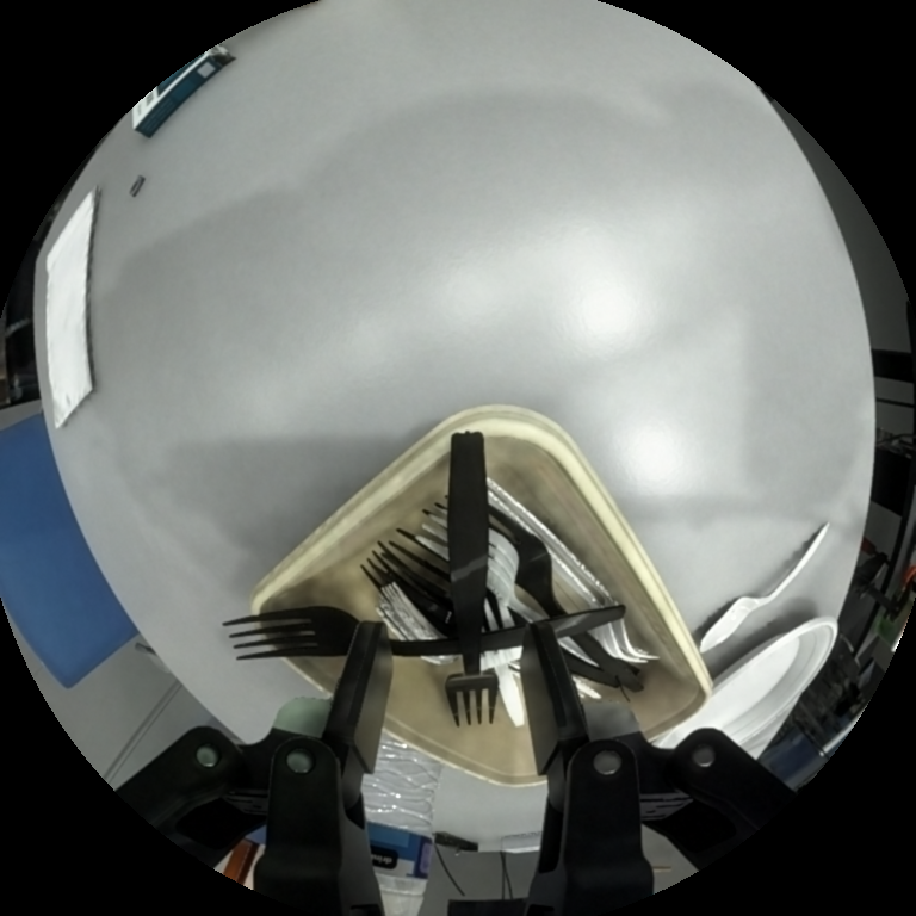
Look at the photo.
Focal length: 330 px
Prompt: Horizontal alignment with the white rectangular sheet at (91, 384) requires moving which way, left or right?
Response: left

Prompt: Forward distance along the gripper's axis, fingertips to the black utensil at (540, 568) (mm)? Number only.
Response: 52

Prompt: Which direction and how far sideways to align the fingertips with the black fork at (470, 449) (mm)? Number only. Use signs: + is right.
Response: +4

Prompt: Gripper needs to go left or right to reach the white spoon?
Response: right

